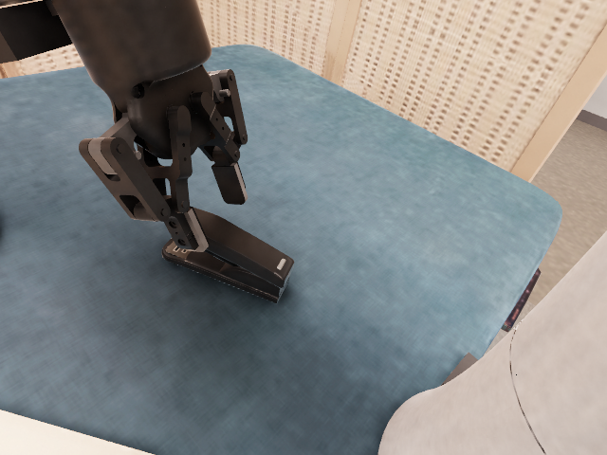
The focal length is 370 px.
Prompt: Work out which of the spot at pixel [207, 302] and the spot at pixel [433, 403] is closer to the camera.
Response: Between the spot at pixel [207, 302] and the spot at pixel [433, 403], the one more in the foreground is the spot at pixel [433, 403].

Prompt: Determine whether the spot at pixel [90, 433] or the spot at pixel [500, 215] is closer to the camera.
Response: Between the spot at pixel [90, 433] and the spot at pixel [500, 215], the lens is nearest to the spot at pixel [90, 433].

Prompt: How far back from the lens is the spot at pixel [192, 448]?
Response: The image puts the spot at pixel [192, 448] at a depth of 23.6 cm.

Prompt: Say whether the spot at pixel [281, 396] is located less than 20 cm from the camera that shot this. Return a boolean.
Response: False

Prompt: The spot at pixel [243, 392] is how far from the camera?
Response: The distance from the camera to the spot at pixel [243, 392] is 26.6 cm.

Prompt: How far is the spot at pixel [192, 448] to the spot at pixel [207, 302]?
Response: A straight line from the spot at pixel [192, 448] to the spot at pixel [207, 302] would be 11.2 cm long.

